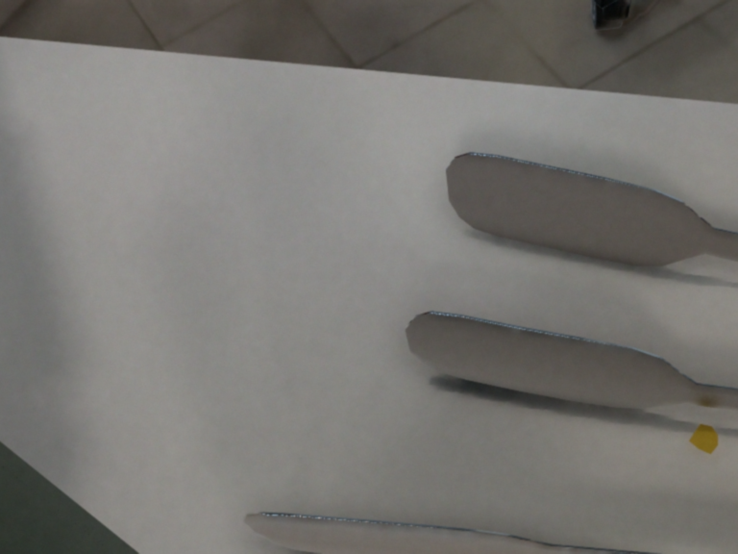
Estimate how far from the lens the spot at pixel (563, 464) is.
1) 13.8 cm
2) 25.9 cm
2
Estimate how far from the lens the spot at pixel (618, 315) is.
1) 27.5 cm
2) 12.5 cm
1
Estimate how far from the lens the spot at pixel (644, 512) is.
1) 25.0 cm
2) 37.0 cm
1
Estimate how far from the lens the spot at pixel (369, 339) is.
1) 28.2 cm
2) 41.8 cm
1
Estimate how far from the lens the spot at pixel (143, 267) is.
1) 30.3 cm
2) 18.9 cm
1
